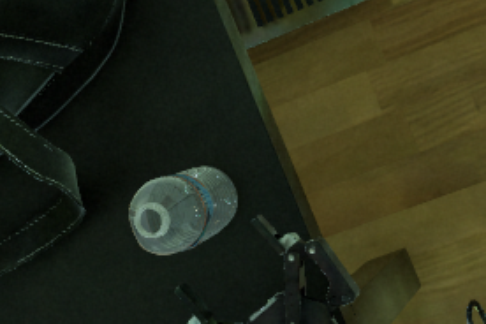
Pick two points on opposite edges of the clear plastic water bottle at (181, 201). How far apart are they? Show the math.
Physical size ~ 6.3 cm
Edge pixels: (174, 174), (194, 246)
Size in the image = sqrt((194 - 174)**2 + (246 - 174)**2) = 75 px
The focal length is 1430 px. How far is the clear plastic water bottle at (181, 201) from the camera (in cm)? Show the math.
Distance from the camera = focal length * physical size / size in the image = 1430 * 6.3 / 75 = 120.1 cm
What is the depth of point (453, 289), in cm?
170.1
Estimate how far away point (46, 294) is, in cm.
142.0
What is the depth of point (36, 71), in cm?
134.9
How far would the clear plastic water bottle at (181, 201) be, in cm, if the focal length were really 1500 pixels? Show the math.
Distance from the camera = focal length * physical size / size in the image = 1500 * 6.3 / 75 = 126.0 cm
